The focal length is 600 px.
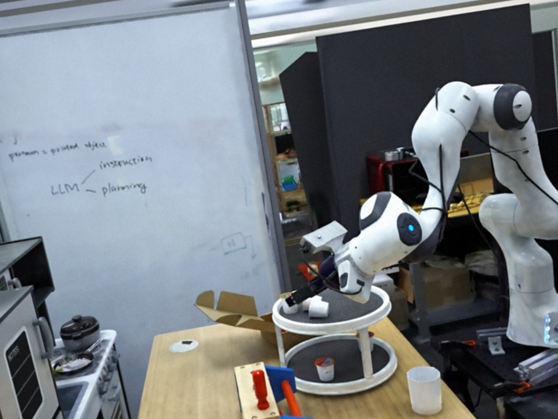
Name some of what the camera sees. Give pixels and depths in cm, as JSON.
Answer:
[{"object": "white mug", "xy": [428, 389], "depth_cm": 130.3}, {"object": "dark cookware", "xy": [70, 327], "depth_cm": 188.8}, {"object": "red toy screwdriver", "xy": [260, 374], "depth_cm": 118.7}, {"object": "brown cardboard box", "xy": [235, 313], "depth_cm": 180.0}]

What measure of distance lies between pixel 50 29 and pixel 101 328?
116.0 cm

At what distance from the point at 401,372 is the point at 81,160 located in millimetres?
1427

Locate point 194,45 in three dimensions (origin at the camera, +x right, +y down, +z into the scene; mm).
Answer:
(-331, -642, 2333)

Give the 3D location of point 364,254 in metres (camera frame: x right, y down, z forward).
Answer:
(0.173, 0.091, 1.207)

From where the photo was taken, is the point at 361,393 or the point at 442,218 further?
the point at 361,393

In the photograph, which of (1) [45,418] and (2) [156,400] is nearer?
(1) [45,418]

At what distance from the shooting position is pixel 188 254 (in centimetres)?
243.7

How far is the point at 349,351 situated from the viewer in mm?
1630

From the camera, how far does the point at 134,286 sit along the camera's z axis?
238.6cm

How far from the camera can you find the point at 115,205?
2320 millimetres

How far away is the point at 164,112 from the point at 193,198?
0.36 m

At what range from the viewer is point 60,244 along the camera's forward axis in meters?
2.28

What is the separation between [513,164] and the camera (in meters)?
1.48

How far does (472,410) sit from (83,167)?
1597 mm

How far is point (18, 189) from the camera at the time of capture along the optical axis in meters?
2.20

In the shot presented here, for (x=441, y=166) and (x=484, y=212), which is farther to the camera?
(x=484, y=212)

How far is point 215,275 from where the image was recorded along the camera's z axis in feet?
8.16
